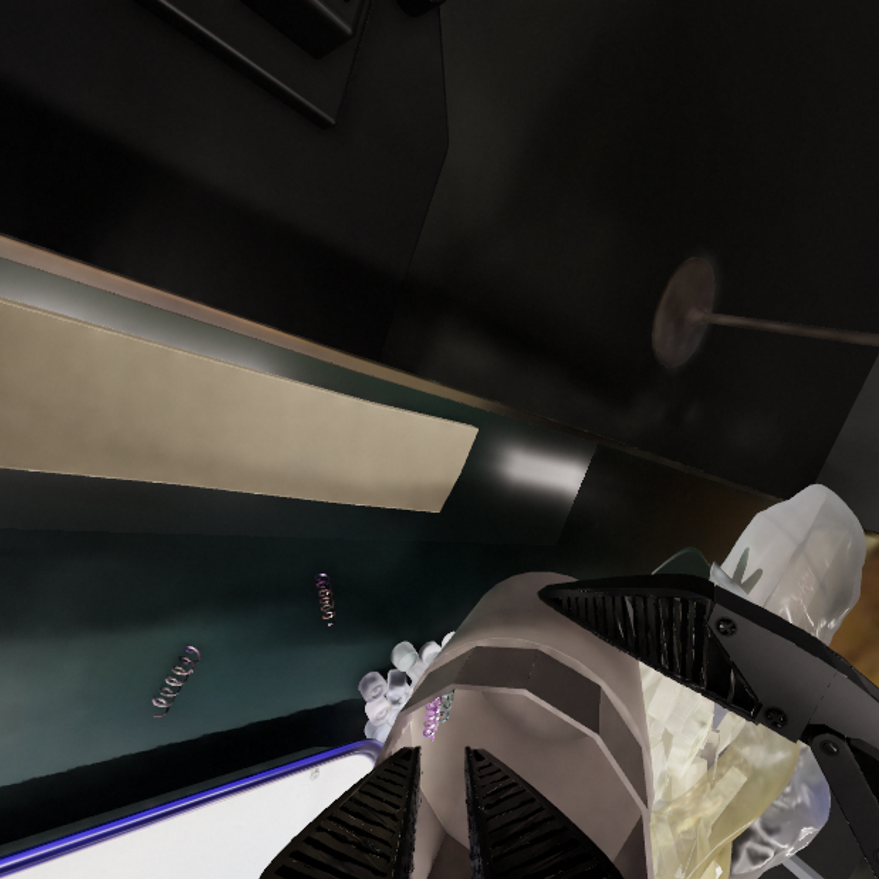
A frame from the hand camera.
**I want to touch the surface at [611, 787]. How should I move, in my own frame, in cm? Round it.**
right by 6, down by 3, forward by 2

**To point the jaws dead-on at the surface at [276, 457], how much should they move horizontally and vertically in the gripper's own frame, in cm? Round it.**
left by 6, up by 8

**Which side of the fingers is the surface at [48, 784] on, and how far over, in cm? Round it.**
left by 13

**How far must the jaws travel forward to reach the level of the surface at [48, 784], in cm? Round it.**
2

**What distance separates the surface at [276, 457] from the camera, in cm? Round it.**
16

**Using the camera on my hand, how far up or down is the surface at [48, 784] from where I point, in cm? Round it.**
down by 3

